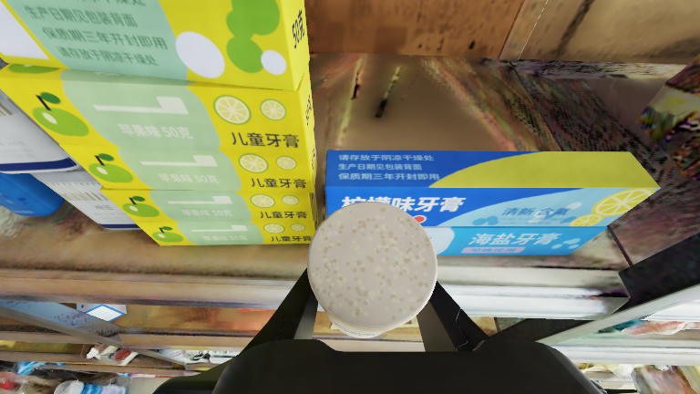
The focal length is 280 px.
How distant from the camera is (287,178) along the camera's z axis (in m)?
0.18

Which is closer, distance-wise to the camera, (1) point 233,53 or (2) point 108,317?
(1) point 233,53

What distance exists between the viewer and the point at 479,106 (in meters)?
0.40

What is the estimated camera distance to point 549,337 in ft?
1.13

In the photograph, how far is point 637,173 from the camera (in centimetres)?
19.2

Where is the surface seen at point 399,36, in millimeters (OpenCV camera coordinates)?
(81, -262, 461)

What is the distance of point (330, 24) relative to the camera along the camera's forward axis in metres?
0.45

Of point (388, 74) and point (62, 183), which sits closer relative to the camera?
point (62, 183)

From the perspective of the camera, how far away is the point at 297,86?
0.13 metres

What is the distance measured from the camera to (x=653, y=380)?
63.9 cm

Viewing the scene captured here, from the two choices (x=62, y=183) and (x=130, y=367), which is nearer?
(x=62, y=183)

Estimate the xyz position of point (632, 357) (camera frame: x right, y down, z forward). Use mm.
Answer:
(472, 267, 473)

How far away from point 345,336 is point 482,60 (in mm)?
516

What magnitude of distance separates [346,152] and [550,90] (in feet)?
1.32

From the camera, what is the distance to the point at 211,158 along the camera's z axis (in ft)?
0.56

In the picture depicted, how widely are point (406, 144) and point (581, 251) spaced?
20.6 centimetres

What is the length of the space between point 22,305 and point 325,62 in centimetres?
50.3
